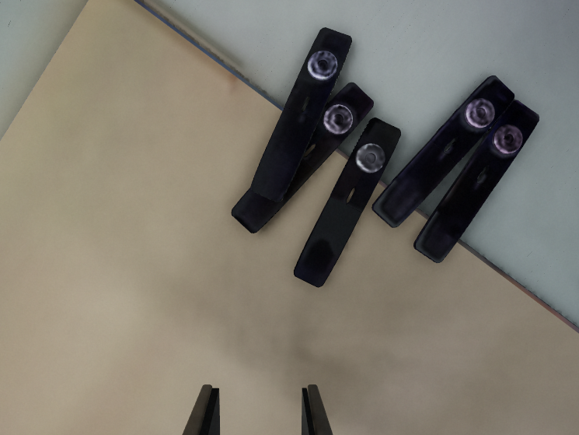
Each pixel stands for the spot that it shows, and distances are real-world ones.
Q1. How far would I have to move to get from pixel (x=486, y=159) to pixel (x=22, y=20) in a straight line?
A1. 25.8 centimetres

Q2. How far away does the black strap at pixel (x=448, y=209) sit from the point where this was shot?
A2. 19.4 centimetres

Q3. Estimate how far from the lens pixel (x=22, y=20) is.
A3. 18.6 centimetres

Q4. Tell me the distance between the camera and pixel (x=403, y=316).
A4. 20.2 centimetres

Q5. Taking depth into account, what's the distance between pixel (x=101, y=351) and the black strap at pixel (x=448, y=209)?
A5. 20.8 centimetres

Q6. Quick one: depth of pixel (x=466, y=36)?
A6. 19.3 centimetres

Q7. What's the depth to pixel (x=181, y=166)?
A7. 18.9 centimetres

Q8. How far does the camera sit from pixel (x=486, y=159)?
A8. 19.4 centimetres

